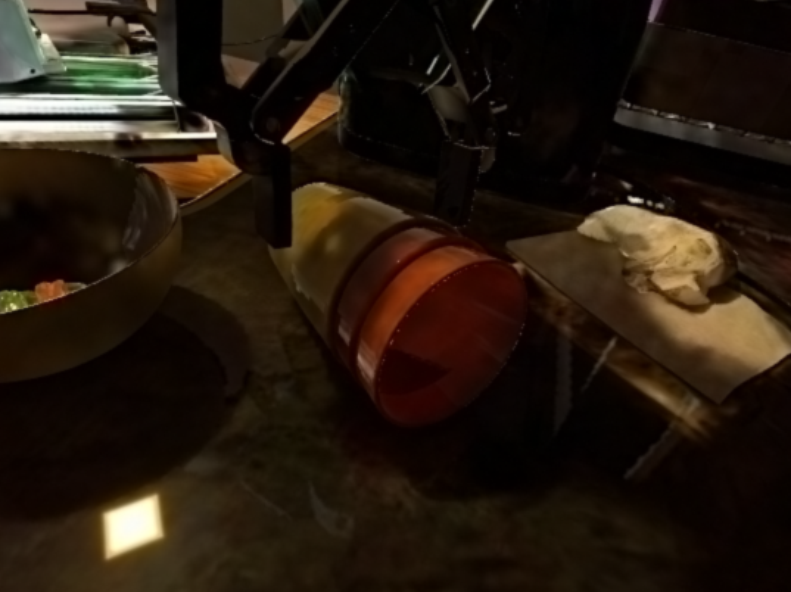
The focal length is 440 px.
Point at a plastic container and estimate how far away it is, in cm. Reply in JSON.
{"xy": [441, 323], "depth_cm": 21.6}
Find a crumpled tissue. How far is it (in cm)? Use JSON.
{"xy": [706, 261], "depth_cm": 28.8}
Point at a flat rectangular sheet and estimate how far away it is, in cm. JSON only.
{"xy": [588, 276], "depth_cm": 30.1}
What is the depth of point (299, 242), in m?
0.186
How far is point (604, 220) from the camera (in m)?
0.336
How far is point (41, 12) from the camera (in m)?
0.774
